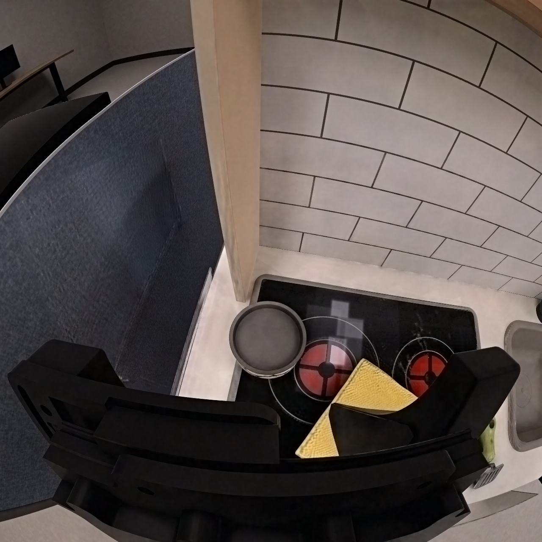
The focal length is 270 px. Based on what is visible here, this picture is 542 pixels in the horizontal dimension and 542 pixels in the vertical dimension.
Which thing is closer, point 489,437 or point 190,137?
point 489,437

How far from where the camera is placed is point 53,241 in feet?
0.708

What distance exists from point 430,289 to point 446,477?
1.004ft

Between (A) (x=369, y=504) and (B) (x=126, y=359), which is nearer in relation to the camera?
(A) (x=369, y=504)

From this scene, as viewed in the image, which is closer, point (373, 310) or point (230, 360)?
point (230, 360)

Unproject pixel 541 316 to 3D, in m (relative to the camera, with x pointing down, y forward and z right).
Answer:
(0.070, 0.252, 0.414)

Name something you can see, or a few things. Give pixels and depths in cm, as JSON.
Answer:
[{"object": "round container", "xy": [253, 342], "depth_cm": 21.8}]

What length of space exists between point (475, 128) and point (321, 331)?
0.733 ft

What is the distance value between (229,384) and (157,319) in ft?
1.304

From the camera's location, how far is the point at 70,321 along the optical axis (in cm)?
26.2

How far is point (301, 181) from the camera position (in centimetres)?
21.6

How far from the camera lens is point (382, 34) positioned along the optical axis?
0.331 ft

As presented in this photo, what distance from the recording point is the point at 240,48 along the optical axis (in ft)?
0.312

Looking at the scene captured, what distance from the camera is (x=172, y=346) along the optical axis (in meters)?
0.698

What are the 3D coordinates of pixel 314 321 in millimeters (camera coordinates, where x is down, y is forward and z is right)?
(50, 257, 43)

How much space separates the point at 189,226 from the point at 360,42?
0.614 m

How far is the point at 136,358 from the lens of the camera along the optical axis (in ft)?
1.553

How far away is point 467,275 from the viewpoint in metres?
0.274
